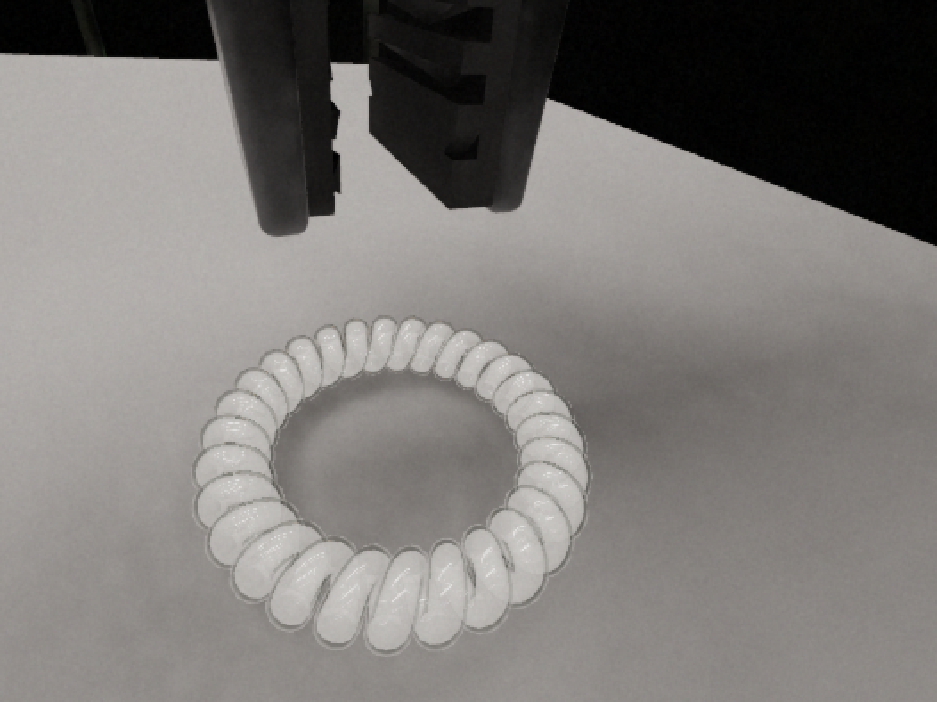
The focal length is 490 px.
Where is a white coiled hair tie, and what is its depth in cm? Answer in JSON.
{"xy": [289, 578], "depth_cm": 4.6}
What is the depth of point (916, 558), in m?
0.064
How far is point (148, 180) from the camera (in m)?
0.151
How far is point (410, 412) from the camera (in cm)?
7.8
